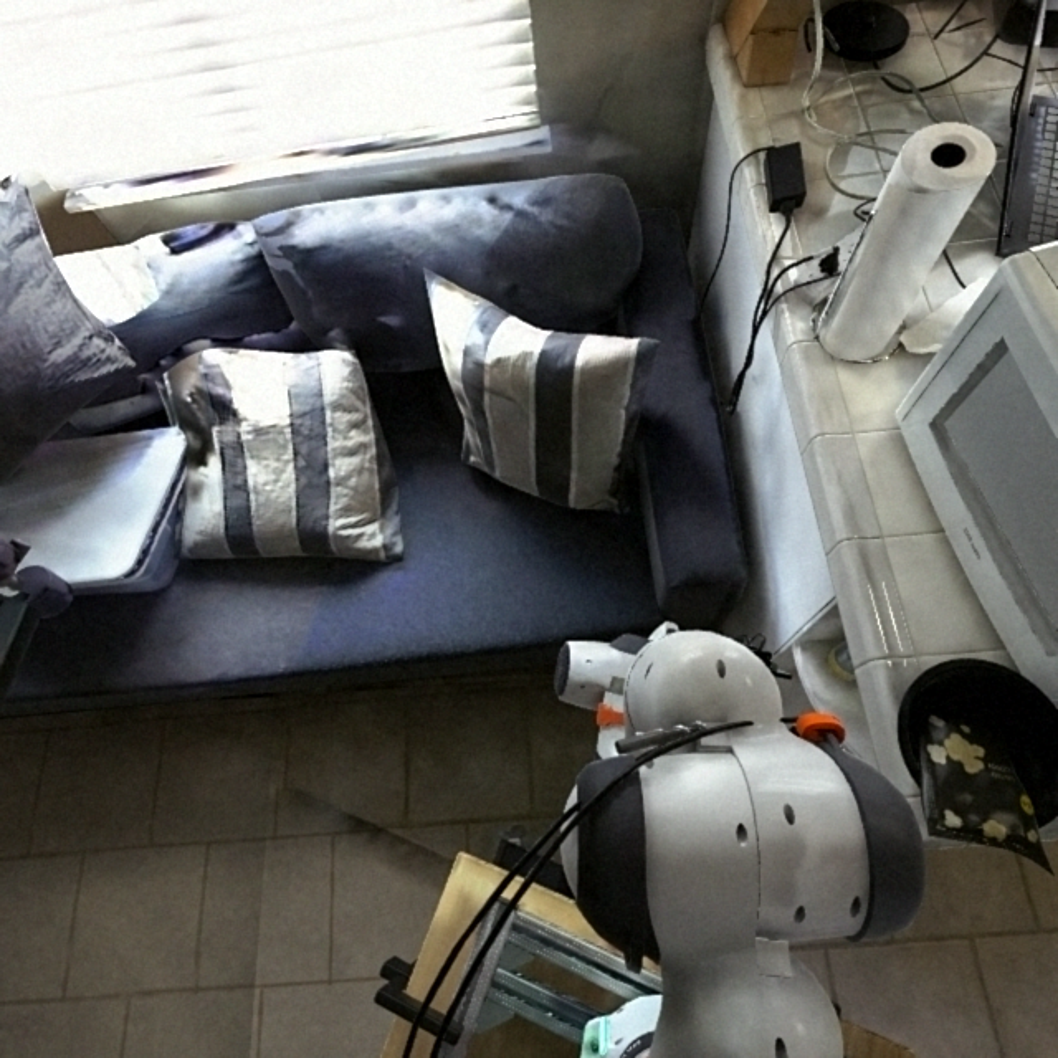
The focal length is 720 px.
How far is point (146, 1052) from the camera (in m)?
1.567
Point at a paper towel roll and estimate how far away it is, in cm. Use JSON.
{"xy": [913, 238], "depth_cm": 81.4}
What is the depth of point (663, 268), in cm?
150.7
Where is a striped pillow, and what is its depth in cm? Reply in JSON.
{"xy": [569, 390], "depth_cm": 122.7}
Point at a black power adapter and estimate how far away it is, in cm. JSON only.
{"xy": [789, 172], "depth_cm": 111.9}
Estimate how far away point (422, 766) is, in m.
1.748
